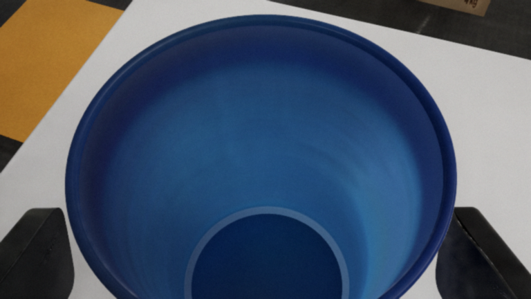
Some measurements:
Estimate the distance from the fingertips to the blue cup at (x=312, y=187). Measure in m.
approximately 0.038 m

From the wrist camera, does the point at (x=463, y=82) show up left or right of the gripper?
right

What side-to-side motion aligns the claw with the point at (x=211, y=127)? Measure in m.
0.012 m left

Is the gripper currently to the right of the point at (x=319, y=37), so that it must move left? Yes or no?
no

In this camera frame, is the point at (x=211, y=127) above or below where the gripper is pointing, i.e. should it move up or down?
up

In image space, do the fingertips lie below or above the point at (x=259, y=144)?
below

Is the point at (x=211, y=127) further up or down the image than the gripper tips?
up

